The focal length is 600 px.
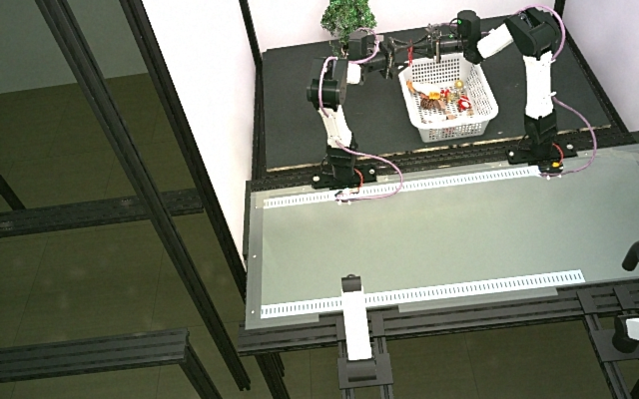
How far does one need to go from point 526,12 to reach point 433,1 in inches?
28.71

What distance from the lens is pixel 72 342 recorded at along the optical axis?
160.6cm

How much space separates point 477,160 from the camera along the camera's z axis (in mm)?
1859

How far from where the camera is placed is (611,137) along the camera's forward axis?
185.8cm

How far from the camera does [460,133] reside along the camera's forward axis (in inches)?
75.20

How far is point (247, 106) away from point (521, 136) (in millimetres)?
942

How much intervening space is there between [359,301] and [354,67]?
0.777m

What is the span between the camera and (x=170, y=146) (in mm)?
3286

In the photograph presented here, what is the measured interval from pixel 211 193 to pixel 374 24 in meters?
1.000

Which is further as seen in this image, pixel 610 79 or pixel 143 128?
pixel 143 128

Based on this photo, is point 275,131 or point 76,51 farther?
point 275,131

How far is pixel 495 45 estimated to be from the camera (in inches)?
68.79

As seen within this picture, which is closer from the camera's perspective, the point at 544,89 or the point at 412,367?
the point at 544,89

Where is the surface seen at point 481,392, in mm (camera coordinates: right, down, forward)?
(580, 691, 2142)

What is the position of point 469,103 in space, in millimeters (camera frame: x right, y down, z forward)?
(507, -325, 2021)

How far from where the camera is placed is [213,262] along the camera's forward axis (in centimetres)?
269.9

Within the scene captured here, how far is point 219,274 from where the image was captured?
8.692 ft
